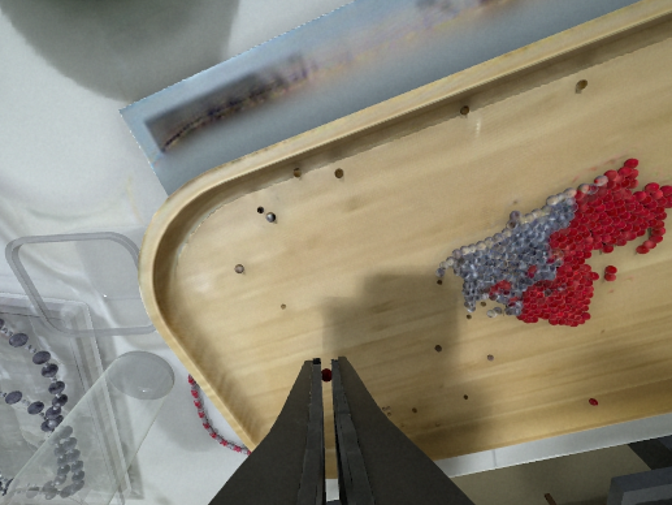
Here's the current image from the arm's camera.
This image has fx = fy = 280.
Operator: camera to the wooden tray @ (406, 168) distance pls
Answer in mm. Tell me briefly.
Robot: Seen from the camera, the wooden tray @ (406, 168) lies at a depth of 116 mm.
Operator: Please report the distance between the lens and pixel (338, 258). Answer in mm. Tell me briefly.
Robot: In this image, the depth of pixel (338, 258) is roughly 130 mm.
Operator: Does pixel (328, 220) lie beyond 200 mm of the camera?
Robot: nope
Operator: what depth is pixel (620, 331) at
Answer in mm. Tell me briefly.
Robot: In camera coordinates, pixel (620, 331) has a depth of 161 mm.
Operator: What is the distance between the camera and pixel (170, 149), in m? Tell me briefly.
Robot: Pixel (170, 149) is at a depth of 0.111 m.
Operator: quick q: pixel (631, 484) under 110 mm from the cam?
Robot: nope
